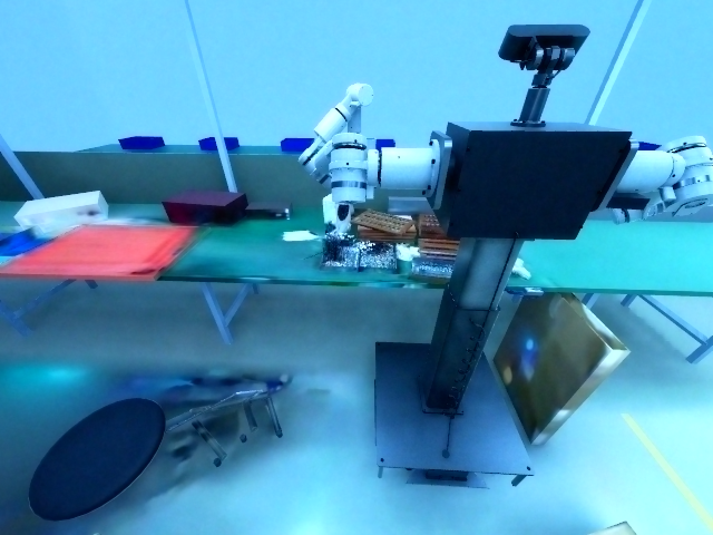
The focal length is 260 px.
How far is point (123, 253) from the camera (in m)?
1.262
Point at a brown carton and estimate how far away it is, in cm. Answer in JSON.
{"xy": [547, 337], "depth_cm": 117.2}
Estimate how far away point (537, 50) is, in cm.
48.8
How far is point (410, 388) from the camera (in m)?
1.194
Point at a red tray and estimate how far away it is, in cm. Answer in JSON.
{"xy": [146, 253], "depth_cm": 126.2}
